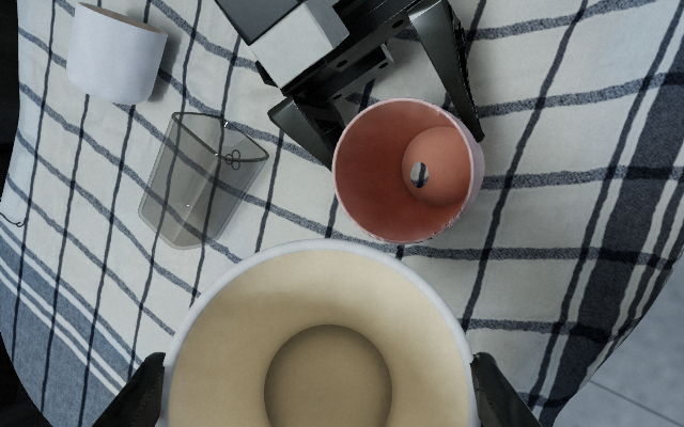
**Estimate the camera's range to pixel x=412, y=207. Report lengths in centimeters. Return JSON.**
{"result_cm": 31.2}

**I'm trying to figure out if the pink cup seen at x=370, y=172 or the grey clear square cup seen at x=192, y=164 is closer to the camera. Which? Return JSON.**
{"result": "pink cup"}

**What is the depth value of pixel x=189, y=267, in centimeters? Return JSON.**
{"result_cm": 42.8}

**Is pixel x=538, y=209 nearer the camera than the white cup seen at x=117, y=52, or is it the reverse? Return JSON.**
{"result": "pixel x=538, y=209"}

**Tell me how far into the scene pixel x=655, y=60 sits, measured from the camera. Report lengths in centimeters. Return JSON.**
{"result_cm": 25.7}

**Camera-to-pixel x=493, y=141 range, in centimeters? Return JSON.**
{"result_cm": 31.0}

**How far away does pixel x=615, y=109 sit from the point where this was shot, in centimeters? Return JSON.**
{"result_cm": 27.5}

